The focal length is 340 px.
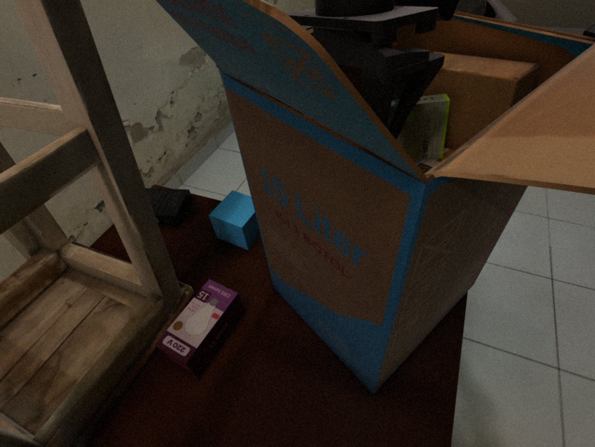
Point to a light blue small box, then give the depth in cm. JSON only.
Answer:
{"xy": [234, 210], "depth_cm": 70.6}

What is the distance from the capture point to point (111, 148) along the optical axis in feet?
1.29

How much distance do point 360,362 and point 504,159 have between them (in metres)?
0.37

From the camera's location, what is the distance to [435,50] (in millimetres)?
456

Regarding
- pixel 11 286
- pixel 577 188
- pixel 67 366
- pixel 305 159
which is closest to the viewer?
pixel 577 188

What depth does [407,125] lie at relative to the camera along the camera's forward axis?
0.40 meters

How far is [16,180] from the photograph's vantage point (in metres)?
0.32

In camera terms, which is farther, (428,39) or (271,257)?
(271,257)

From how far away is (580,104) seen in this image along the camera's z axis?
215 millimetres

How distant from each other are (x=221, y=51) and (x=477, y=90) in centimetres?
29.1

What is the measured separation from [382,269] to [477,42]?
1.042 feet

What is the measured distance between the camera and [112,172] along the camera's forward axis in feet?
1.33

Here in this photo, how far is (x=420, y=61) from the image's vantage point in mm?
226

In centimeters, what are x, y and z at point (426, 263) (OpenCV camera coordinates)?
(11.7, 3.6, 30.4)

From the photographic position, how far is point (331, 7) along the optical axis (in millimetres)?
227

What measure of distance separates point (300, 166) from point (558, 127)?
0.631 feet

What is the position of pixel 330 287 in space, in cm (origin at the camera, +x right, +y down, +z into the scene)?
(4.2, 8.1, 42.7)

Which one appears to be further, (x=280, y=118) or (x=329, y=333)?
(x=329, y=333)
